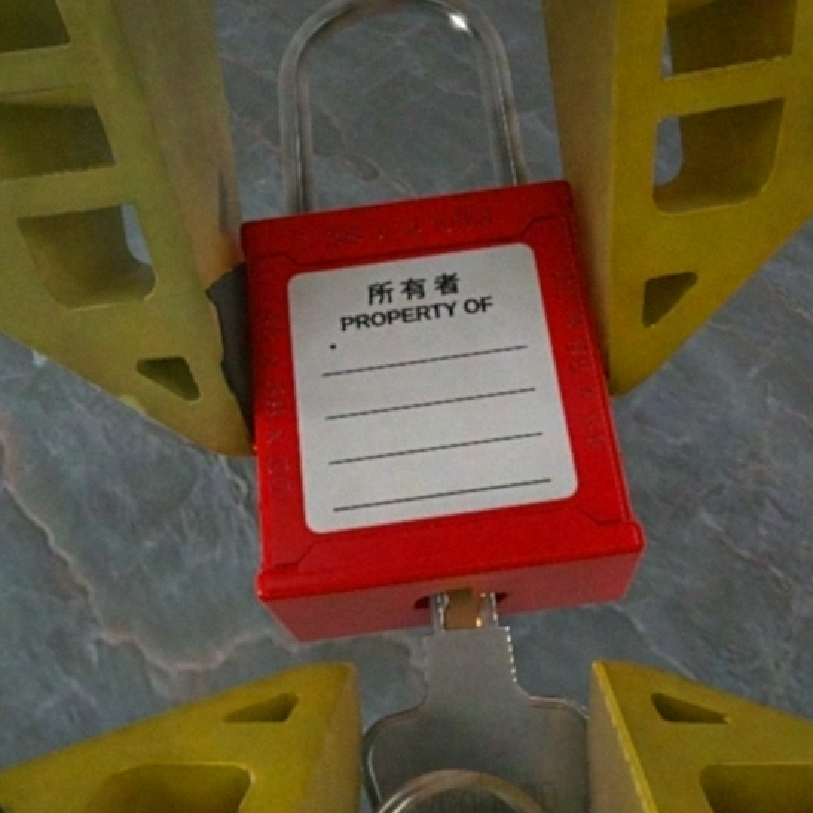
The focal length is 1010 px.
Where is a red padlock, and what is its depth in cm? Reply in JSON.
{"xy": [436, 407], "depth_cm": 10.3}
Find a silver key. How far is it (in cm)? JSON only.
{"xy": [452, 779], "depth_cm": 9.0}
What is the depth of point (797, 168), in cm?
9.4
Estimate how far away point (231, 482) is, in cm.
20.7
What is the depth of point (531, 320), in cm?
10.7
